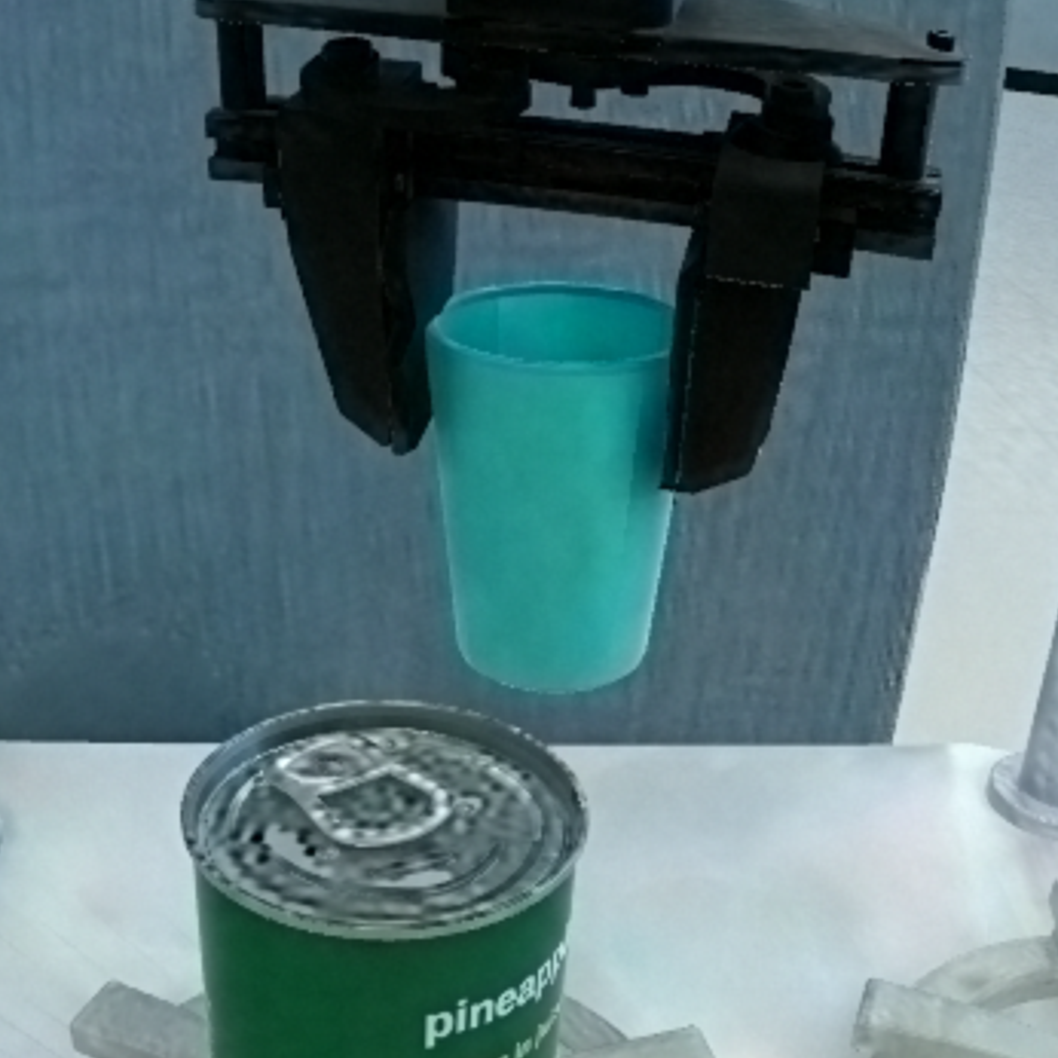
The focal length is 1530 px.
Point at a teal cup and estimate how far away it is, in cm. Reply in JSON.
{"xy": [570, 451], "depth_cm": 20.7}
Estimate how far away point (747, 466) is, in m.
0.205
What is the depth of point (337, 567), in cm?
48.9
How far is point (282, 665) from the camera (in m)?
0.508
